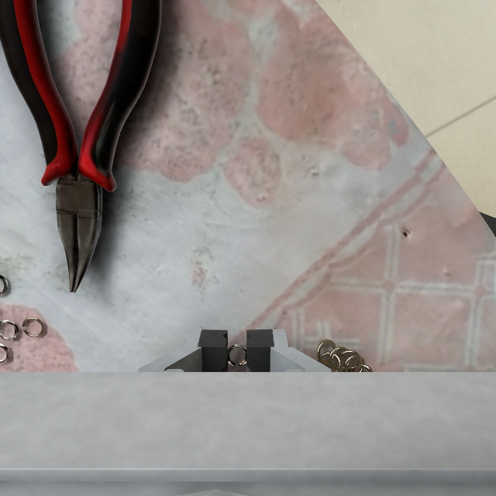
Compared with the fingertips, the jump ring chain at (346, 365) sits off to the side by 4 centimeters to the right.
